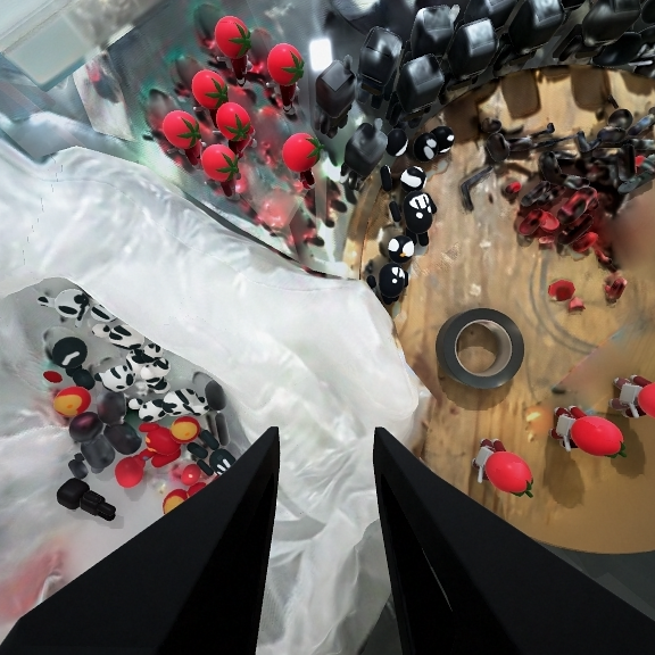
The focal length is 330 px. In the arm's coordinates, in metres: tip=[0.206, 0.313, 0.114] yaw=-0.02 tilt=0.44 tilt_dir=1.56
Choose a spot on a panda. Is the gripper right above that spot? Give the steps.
Panda: pixel (80, 303)
Going straight down, the gripper lands at: (324, 384)
Error right in the picture: about -0.202 m
Error up in the picture: about 0.065 m
Picture right, in the arm's axes = (cos(yaw), sin(yaw)) = (cos(-0.02), sin(-0.02)) = (1.000, -0.020)
Picture up, in the arm's axes = (-sin(yaw), cos(yaw)) = (0.020, 1.000)
Move = error right * picture right + error up * picture up = -0.202 * (1.000, -0.020) + 0.065 * (0.020, 1.000) = (-0.201, 0.069) m
Goal = tip + move = (0.206, 0.313) + (-0.201, 0.069) = (0.005, 0.382) m
Distance to move = sqrt((-0.201)^2 + 0.069^2) = 0.213 m
Lined up (within 0.02 m)? 0.213 >= 0.02, so no
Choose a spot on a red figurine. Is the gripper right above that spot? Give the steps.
Red figurine: pixel (221, 159)
Going straight down, the gripper lands at: (324, 384)
Error right in the picture: about -0.076 m
Error up in the picture: about 0.168 m
Picture right, in the arm's axes = (cos(yaw), sin(yaw)) = (cos(-0.02), sin(-0.02)) = (1.000, -0.020)
Picture up, in the arm's axes = (-sin(yaw), cos(yaw)) = (0.020, 1.000)
Move = error right * picture right + error up * picture up = -0.076 * (1.000, -0.020) + 0.168 * (0.020, 1.000) = (-0.073, 0.170) m
Goal = tip + move = (0.206, 0.313) + (-0.073, 0.170) = (0.133, 0.483) m
Distance to move = sqrt((-0.073)^2 + 0.170^2) = 0.185 m
Lined up (within 0.02 m)? 0.185 >= 0.02, so no
